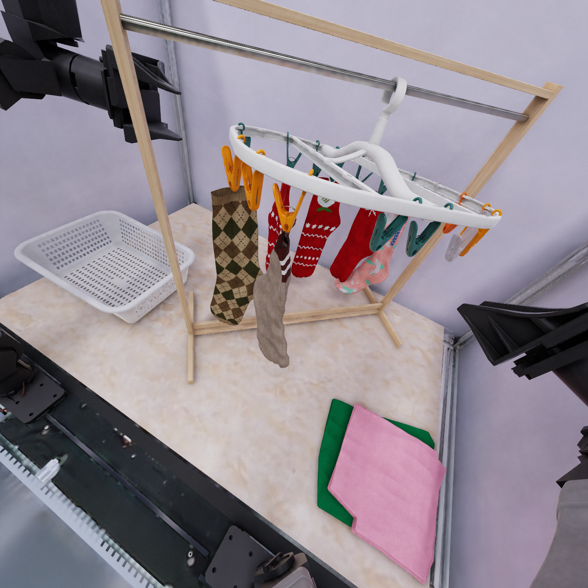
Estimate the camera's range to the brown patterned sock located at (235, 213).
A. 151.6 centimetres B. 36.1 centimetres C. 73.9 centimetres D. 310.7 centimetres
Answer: B.
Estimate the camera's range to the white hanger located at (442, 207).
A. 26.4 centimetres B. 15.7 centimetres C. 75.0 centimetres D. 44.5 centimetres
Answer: A.
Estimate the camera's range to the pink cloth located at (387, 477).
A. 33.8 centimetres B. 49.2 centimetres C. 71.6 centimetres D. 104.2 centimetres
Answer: B.
